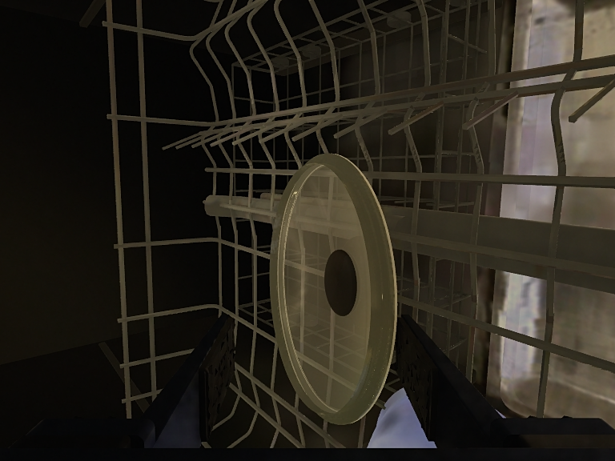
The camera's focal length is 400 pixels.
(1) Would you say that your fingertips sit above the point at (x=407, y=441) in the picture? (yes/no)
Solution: Yes.
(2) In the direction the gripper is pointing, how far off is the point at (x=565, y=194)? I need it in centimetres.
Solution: About 30.7 centimetres.
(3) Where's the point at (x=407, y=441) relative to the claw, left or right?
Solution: Right.
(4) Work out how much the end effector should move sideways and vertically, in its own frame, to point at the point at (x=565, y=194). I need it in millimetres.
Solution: Right: 304 millimetres, up: 56 millimetres.
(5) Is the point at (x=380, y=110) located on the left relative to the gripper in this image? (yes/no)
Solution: No.
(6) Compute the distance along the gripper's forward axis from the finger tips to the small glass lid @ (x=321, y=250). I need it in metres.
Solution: About 0.095 metres.
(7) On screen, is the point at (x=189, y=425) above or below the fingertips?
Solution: Below.
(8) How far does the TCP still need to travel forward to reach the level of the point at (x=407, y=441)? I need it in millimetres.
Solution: About 17 millimetres.
